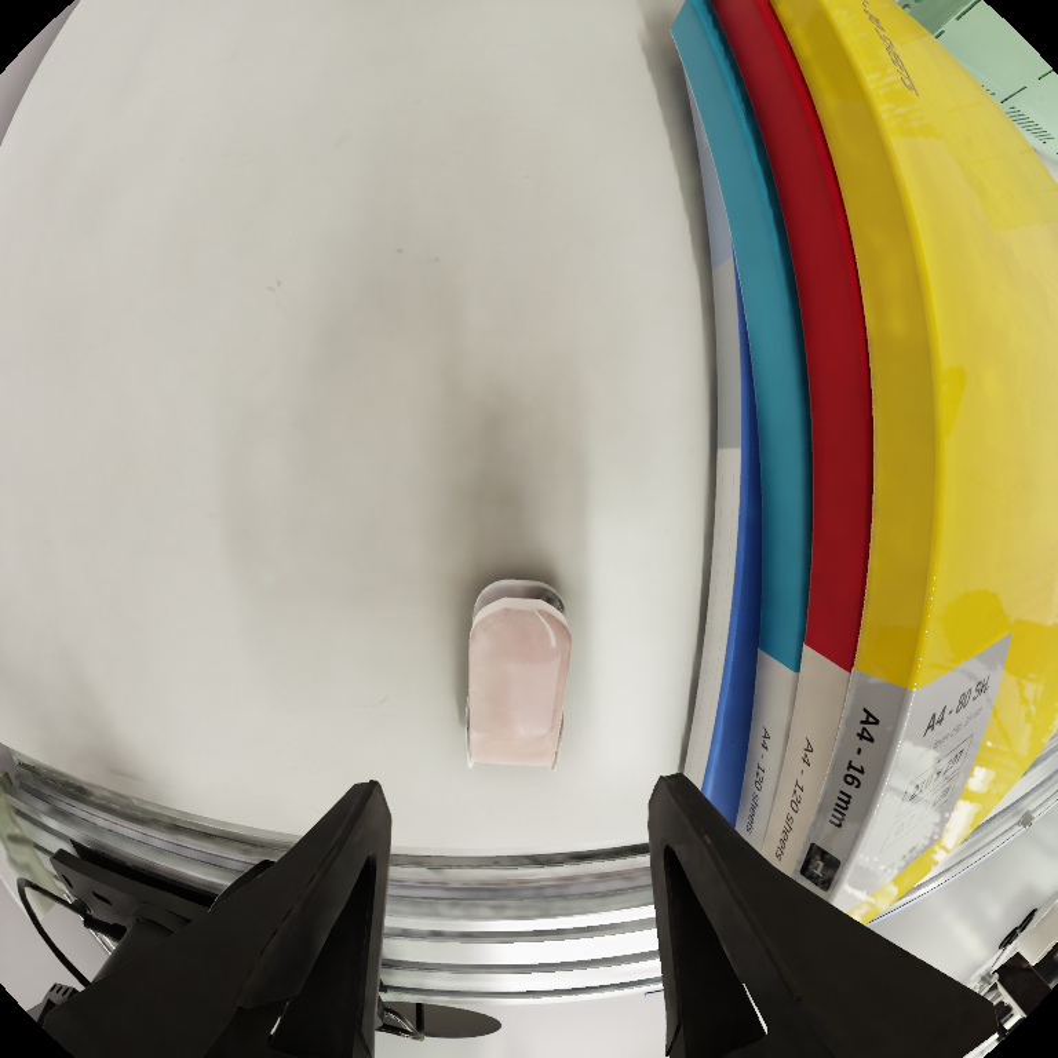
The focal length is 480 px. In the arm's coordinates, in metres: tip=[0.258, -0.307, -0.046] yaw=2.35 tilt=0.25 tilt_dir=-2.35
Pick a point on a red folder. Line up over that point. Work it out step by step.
Red folder: pixel (853, 504)
Where the gripper would land: (515, 735)
Gap right in the image ≈ 0.070 m
Gap up in the image ≈ 0.063 m
Image right, in the arm's axes = (cos(yaw), sin(yaw)) = (cos(2.35), sin(2.35)) = (-0.703, 0.711)
Image up, in the arm's axes = (-sin(yaw), cos(yaw)) = (-0.711, -0.703)
Move = gap right * image right + gap up * image up = 0.070 * (-0.703, 0.711) + 0.063 * (-0.711, -0.703) = (-0.094, 0.005) m
Goal = tip + move = (0.258, -0.307) + (-0.094, 0.005) = (0.164, -0.302) m
Length of the move = sqrt((-0.094)^2 + 0.005^2) = 0.094 m
Already lined up (within 0.02 m)? 0.094 >= 0.02, so no
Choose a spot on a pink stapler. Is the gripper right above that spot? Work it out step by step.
Pink stapler: pixel (514, 710)
Where the gripper would land: (515, 735)
Gap right in the image ≈ 0.000 m
Gap up in the image ≈ 0.008 m
Image right, in the arm's axes = (cos(yaw), sin(yaw)) = (cos(2.35), sin(2.35)) = (-0.703, 0.711)
Image up, in the arm's axes = (-sin(yaw), cos(yaw)) = (-0.711, -0.703)
Move = gap right * image right + gap up * image up = 0.000 * (-0.703, 0.711) + 0.008 * (-0.711, -0.703) = (-0.006, -0.006) m
Goal = tip + move = (0.258, -0.307) + (-0.006, -0.006) = (0.252, -0.313) m
Length of the move = sqrt((-0.006)^2 + (-0.006)^2) = 0.008 m
Lined up (within 0.02 m)? 0.008 < 0.02, so yes
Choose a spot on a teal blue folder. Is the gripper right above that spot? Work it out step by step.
Teal blue folder: pixel (785, 440)
Where the gripper would land: (515, 735)
Gap right in the image ≈ 0.067 m
Gap up in the image ≈ 0.077 m
Image right, in the arm's axes = (cos(yaw), sin(yaw)) = (cos(2.35), sin(2.35)) = (-0.703, 0.711)
Image up, in the arm's axes = (-sin(yaw), cos(yaw)) = (-0.711, -0.703)
Move = gap right * image right + gap up * image up = 0.067 * (-0.703, 0.711) + 0.077 * (-0.711, -0.703) = (-0.102, -0.006) m
Goal = tip + move = (0.258, -0.307) + (-0.102, -0.006) = (0.156, -0.313) m
Length of the move = sqrt((-0.102)^2 + (-0.006)^2) = 0.102 m
Lined up (within 0.02 m)? 0.102 >= 0.02, so no
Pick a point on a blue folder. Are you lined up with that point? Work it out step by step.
Blue folder: pixel (737, 418)
Where the gripper would land: (515, 735)
Gap right in the image ≈ 0.061 m
Gap up in the image ≈ 0.083 m
Image right, in the arm's axes = (cos(yaw), sin(yaw)) = (cos(2.35), sin(2.35)) = (-0.703, 0.711)
Image up, in the arm's axes = (-sin(yaw), cos(yaw)) = (-0.711, -0.703)
Move = gap right * image right + gap up * image up = 0.061 * (-0.703, 0.711) + 0.083 * (-0.711, -0.703) = (-0.102, -0.015) m
Goal = tip + move = (0.258, -0.307) + (-0.102, -0.015) = (0.156, -0.322) m
Length of the move = sqrt((-0.102)^2 + (-0.015)^2) = 0.103 m
Lined up (within 0.02 m)? 0.103 >= 0.02, so no
